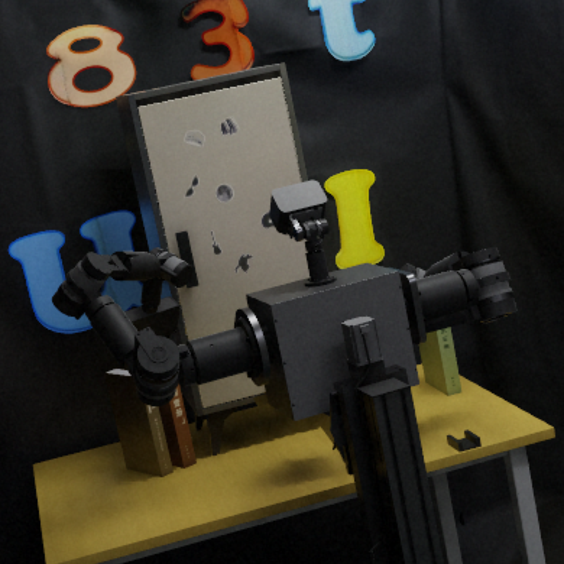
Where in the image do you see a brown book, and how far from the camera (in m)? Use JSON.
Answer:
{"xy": [139, 444], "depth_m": 3.146}

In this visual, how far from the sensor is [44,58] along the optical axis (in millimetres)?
3366

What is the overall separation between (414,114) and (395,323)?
135.9cm

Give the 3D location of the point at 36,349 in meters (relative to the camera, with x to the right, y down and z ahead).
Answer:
(-0.683, 0.187, 3.433)

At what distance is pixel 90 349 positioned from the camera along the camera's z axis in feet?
11.451

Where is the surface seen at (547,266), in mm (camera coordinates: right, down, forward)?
(772, -44, 3612)

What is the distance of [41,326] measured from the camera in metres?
3.425

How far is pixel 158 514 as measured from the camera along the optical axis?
2.852 meters

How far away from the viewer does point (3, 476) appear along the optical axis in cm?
347.7

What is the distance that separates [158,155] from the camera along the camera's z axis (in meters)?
3.035

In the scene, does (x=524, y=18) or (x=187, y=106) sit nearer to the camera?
(x=187, y=106)

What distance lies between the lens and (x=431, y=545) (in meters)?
2.443

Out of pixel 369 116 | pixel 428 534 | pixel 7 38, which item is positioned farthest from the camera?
pixel 369 116

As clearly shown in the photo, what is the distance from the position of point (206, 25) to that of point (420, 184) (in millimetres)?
828

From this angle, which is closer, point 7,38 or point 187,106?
point 187,106

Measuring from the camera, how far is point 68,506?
302.5 cm

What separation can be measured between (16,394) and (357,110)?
4.264 ft

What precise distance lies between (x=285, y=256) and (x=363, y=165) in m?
0.703
